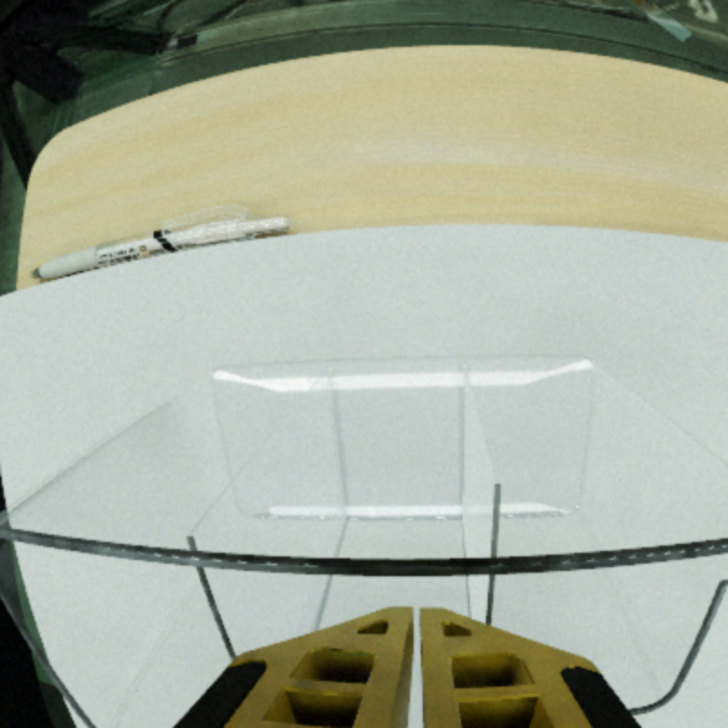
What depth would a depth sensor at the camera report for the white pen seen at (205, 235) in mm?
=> 182
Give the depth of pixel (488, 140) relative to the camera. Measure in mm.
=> 175
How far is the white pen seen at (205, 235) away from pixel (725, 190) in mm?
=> 227
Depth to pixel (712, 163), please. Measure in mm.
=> 159
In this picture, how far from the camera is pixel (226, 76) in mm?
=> 194
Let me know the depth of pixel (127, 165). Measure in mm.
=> 200
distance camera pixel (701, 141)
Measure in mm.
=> 160
